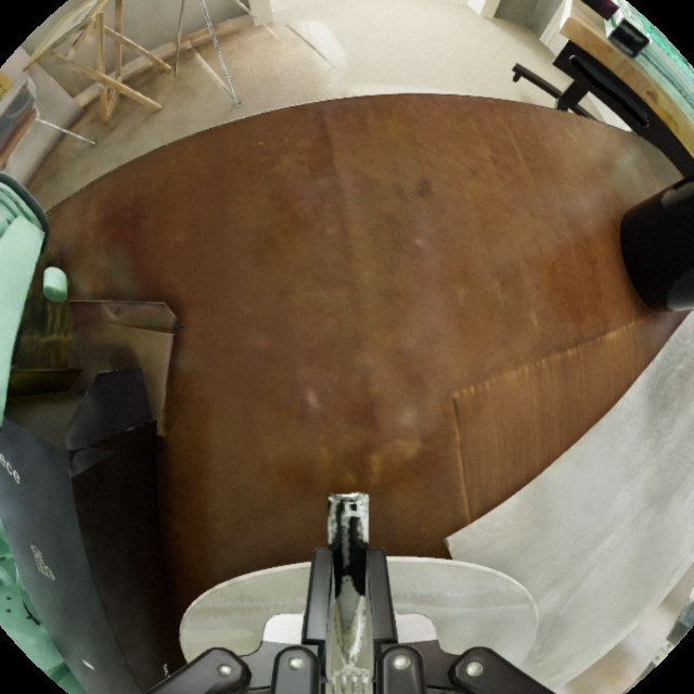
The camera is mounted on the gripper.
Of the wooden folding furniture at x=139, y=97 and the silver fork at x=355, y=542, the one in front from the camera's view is the silver fork.
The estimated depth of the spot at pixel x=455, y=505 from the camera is 13.7 centimetres.
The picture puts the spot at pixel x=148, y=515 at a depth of 12.1 centimetres.
